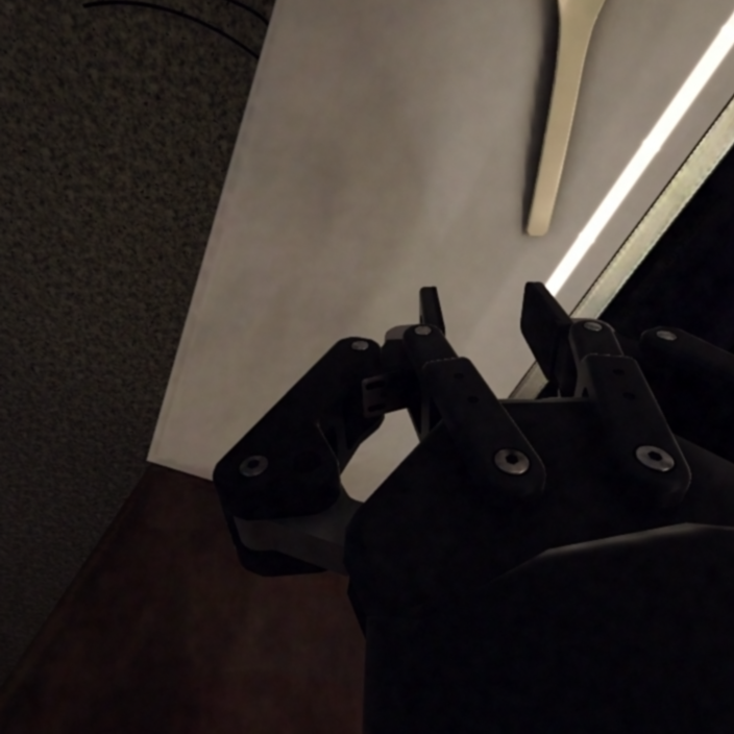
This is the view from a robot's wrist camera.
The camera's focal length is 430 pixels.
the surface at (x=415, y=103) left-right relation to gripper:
Left.
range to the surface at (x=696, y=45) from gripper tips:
16 centimeters.
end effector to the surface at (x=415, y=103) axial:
7 centimeters.
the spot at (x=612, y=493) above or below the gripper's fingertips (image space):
Below.
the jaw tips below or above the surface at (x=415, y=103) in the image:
Below.
